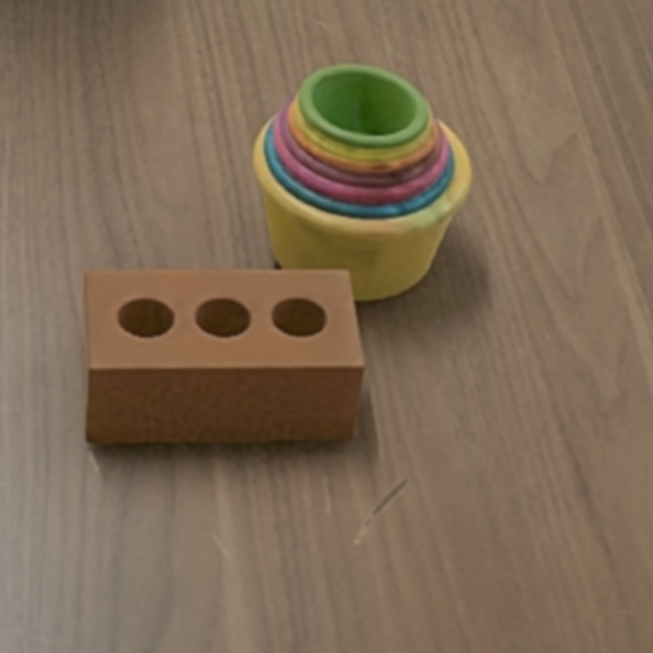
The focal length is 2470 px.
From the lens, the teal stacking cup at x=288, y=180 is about 955 millimeters away.
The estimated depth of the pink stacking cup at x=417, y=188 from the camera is 953 millimeters.
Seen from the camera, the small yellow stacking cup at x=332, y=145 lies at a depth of 943 millimeters.
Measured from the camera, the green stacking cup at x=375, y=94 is 977 millimeters away.
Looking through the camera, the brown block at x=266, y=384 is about 903 millimeters away.
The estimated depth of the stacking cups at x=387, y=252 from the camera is 961 millimeters.
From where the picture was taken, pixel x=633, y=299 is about 1002 millimeters away.
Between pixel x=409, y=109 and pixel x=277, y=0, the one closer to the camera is pixel x=409, y=109.
